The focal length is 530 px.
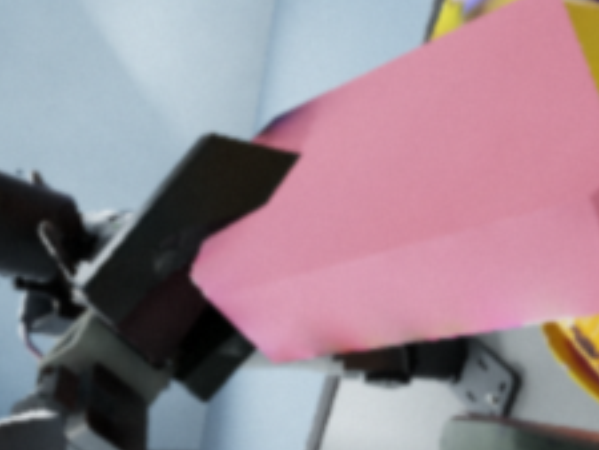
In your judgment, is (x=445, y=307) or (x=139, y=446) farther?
(x=139, y=446)

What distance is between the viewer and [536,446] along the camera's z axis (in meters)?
0.089

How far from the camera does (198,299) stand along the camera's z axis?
0.865 feet

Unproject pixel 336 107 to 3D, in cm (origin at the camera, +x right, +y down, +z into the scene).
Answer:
(1.4, -5.2, 24.5)

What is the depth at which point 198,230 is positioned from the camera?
221 mm

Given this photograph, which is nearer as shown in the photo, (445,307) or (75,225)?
(445,307)

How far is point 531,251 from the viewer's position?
152 mm

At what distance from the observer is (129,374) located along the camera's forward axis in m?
0.255

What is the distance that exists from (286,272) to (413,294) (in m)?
0.040

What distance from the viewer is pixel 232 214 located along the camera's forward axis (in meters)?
0.220

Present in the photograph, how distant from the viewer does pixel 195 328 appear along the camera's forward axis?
0.287 metres

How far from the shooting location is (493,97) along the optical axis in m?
0.187

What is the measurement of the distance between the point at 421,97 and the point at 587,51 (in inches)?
5.16

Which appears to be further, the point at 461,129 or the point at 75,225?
the point at 75,225

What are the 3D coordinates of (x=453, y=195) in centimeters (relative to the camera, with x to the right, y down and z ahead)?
(4.2, -0.8, 16.2)

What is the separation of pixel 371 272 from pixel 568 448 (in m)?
0.089

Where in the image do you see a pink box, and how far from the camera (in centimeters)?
[429, 190], 17.0 centimeters

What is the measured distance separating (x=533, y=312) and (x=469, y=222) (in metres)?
0.039
